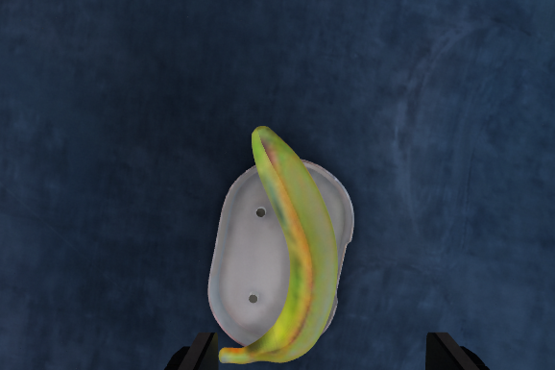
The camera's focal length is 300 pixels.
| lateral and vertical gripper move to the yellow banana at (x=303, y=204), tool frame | Left 5 mm; up 47 mm. |
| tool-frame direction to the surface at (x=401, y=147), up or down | Up. |
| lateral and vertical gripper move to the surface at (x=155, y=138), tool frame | Left 130 mm; up 95 mm. |
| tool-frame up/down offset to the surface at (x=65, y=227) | Up 20 mm. |
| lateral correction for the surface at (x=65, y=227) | Left. |
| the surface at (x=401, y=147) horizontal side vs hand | Right. |
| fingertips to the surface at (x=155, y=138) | 211 mm. |
